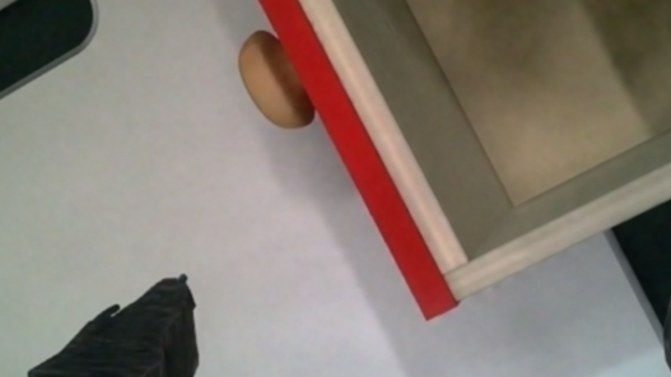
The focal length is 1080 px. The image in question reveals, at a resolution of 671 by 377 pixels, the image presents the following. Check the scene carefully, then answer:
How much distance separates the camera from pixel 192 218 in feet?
0.97

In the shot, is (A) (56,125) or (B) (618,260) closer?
(B) (618,260)

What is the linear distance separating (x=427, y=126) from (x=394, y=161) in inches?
1.07

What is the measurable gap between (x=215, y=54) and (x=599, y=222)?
0.447ft

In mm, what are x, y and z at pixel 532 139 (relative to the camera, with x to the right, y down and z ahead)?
(50, -12, 273)

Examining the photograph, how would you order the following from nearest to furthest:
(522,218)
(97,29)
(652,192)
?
(652,192) → (522,218) → (97,29)

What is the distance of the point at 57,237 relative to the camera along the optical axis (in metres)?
0.30

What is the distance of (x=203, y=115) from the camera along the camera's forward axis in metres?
0.29

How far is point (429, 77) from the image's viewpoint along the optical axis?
0.25 meters

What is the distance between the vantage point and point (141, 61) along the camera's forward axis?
0.29 metres

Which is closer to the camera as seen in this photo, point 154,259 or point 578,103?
point 578,103

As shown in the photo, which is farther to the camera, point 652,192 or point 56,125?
point 56,125

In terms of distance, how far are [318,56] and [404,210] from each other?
0.104ft

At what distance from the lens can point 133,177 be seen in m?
0.30

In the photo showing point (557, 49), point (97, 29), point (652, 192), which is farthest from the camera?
point (97, 29)

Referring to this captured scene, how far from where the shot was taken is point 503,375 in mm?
282

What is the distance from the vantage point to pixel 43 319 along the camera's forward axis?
1.006 ft

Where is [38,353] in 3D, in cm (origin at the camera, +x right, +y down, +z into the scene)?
(-8.4, 4.7, 30.8)

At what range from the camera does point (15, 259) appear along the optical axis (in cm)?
30.7

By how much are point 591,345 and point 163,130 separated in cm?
12.7

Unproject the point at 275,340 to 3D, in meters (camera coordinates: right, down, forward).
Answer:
(-0.016, 0.041, 0.293)

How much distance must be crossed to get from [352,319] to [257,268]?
29 mm
